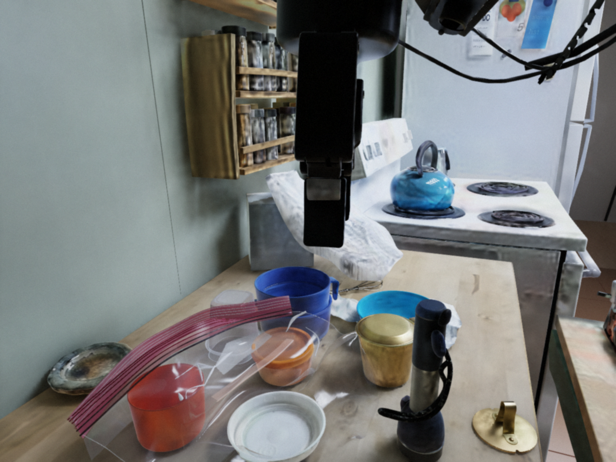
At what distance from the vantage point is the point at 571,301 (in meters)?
1.016

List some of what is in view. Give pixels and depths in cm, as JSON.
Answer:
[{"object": "gold lid", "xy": [495, 434], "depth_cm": 41.0}, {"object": "small white plastic lid", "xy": [297, 417], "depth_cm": 43.5}, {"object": "orange container", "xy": [290, 364], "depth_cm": 47.2}, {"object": "blue kettle", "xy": [412, 195], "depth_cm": 119.1}, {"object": "pocket torch", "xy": [420, 444], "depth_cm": 37.4}]

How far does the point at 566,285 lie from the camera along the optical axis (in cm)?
101.1

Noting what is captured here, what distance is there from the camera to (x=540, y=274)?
1026 millimetres

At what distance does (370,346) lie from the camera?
46.8cm

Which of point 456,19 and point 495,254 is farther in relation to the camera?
point 495,254

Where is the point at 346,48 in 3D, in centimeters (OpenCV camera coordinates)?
(1.7, -8.2, 18.6)

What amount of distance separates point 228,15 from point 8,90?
0.473m

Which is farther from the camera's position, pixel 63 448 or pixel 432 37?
pixel 432 37

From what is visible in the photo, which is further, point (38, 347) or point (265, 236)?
point (265, 236)

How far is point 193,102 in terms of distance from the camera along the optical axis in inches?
27.00

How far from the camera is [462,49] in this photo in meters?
1.804

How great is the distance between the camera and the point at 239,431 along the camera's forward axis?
1.354 ft

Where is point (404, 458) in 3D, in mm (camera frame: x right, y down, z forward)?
(91, 213, 388)

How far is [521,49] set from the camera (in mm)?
1726

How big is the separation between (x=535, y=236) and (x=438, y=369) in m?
0.789

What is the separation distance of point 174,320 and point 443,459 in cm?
42.8

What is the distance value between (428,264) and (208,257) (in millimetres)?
438
